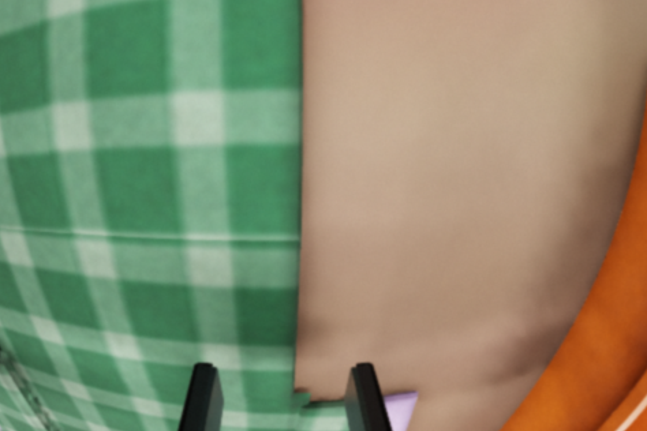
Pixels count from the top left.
1. To get my fingers lined up with pixel (522, 167), which way and how far do I move sideways? Round it.
The left/right gap between the gripper fingers and pixel (522, 167) measures 8cm right.
2. On which side, left or right, of the fingers is pixel (253, 323)?
The lateral correction needed for pixel (253, 323) is to the left.
3. For the next grasp on pixel (202, 270), shift left or shift right?
Relative to the gripper, pixel (202, 270) is on the left.
